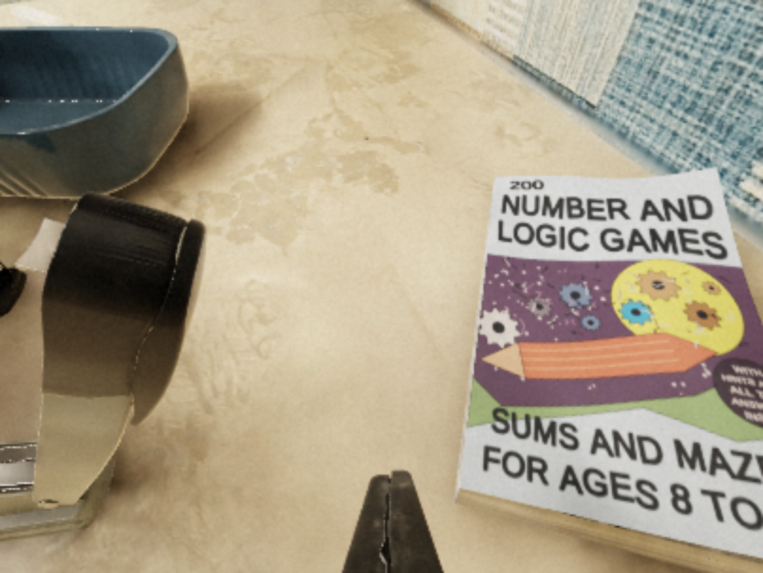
Measured along the approach axis, the fingertips are short of the book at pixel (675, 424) by 0.060 metres.
In the pointing direction, the distance still to close between the jaws and pixel (658, 564) is 0.038 metres.
Measured sideways from the fingers, the position of the book is 0.108 metres to the right.
The side offset from the fingertips to pixel (658, 564) works out to 0.099 metres to the right.
From the fingertips, the distance to pixel (729, 265) comes to 0.210 metres.
For the arm to point straight at pixel (658, 564), its up/down shift in the gripper's own frame is 0.083 metres down.
